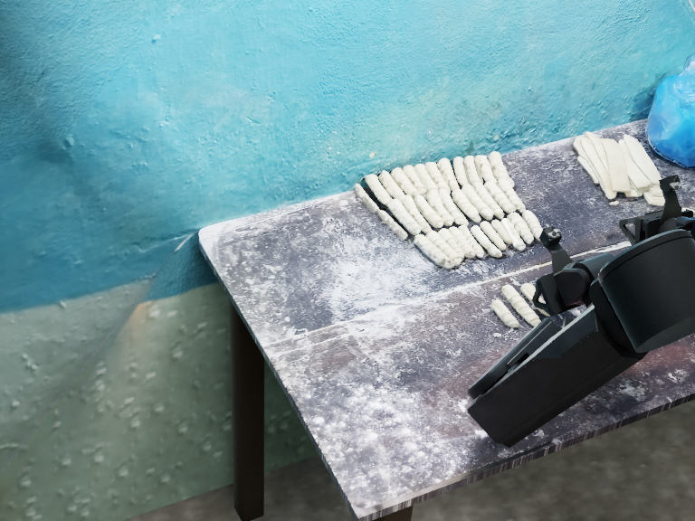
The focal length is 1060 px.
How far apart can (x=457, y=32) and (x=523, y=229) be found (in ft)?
1.27

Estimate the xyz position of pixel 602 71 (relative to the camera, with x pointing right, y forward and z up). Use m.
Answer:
(0.527, 2.189, 0.390)

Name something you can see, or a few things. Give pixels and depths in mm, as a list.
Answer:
- dough roll (446, 197): 2036 mm
- dough strip (618, 167): 2143 mm

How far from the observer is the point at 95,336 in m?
2.03

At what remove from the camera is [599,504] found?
253.2cm

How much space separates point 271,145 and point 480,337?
1.696ft

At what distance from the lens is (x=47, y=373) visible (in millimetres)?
2037

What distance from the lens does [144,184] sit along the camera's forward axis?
186.1 cm

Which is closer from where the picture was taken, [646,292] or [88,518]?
[646,292]

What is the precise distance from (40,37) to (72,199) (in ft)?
1.04

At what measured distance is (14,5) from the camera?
1.55 meters

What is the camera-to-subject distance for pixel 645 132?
7.414 feet

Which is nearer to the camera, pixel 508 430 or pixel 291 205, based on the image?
pixel 508 430

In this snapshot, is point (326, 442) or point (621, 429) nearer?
point (326, 442)

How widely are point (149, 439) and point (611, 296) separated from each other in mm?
1318

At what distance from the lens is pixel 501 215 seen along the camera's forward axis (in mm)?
2038

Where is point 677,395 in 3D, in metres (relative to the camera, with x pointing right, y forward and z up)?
(0.536, 1.720, -0.220)

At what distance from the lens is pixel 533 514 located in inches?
98.42
